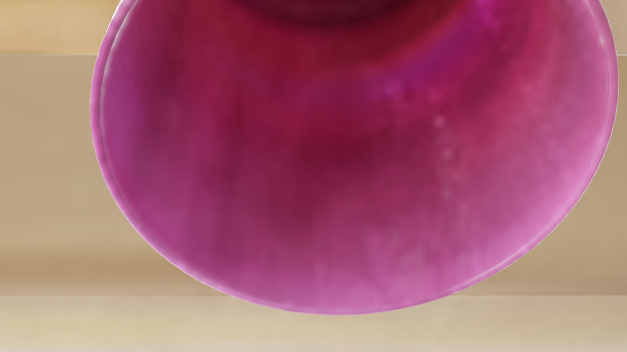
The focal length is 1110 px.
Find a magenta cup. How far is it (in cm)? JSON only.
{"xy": [444, 158], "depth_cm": 19.9}
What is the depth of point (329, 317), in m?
0.379
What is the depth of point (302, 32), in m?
0.236
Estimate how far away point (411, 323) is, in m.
0.379
